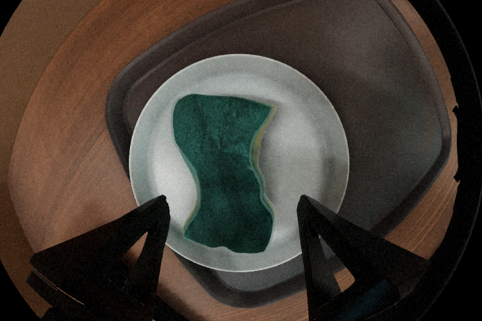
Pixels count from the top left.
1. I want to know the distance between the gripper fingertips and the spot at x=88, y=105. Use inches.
approximately 8.5 inches
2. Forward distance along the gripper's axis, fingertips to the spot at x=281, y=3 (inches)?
approximately 4.8 inches
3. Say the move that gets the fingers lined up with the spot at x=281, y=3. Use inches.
2.1 inches right; 6.1 inches up
